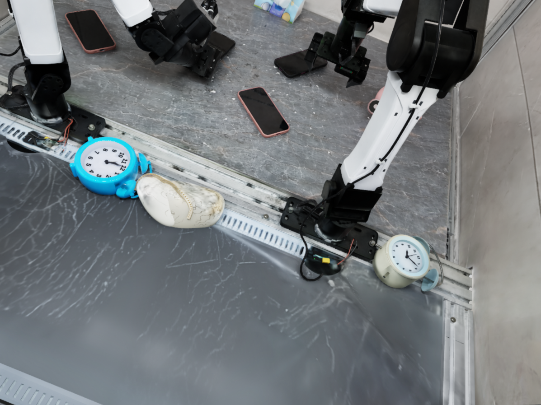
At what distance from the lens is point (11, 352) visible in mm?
498

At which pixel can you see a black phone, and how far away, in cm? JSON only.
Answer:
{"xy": [261, 101], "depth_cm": 86.3}

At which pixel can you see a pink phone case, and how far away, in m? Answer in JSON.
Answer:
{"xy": [250, 115], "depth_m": 0.836}

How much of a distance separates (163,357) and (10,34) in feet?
2.658

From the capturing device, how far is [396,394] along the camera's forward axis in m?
0.591

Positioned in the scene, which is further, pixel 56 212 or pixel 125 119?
pixel 125 119

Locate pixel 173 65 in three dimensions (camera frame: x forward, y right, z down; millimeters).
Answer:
(876, -242, -342)

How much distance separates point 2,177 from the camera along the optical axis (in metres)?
0.625

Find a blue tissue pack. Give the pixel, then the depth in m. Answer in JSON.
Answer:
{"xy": [289, 7], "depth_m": 1.060}

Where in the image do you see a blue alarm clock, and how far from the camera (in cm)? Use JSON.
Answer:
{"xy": [97, 163], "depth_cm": 63.1}

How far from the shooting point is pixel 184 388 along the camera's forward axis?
1.721ft

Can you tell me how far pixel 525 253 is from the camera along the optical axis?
636 mm

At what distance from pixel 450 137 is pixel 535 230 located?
41.1 centimetres

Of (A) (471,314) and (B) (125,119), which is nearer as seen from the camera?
(A) (471,314)

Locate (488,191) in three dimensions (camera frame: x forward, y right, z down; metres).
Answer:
(0.822, 0.502, -0.026)

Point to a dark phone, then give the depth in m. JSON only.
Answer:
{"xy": [84, 27], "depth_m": 0.858}

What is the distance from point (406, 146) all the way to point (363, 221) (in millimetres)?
357

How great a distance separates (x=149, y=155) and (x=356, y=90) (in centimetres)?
59.4

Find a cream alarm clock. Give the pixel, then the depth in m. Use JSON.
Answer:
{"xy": [392, 258], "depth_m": 0.654}

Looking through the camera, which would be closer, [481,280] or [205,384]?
[205,384]

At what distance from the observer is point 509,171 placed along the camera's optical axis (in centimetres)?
78.0

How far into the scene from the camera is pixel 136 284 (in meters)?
0.584

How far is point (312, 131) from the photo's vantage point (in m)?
0.868
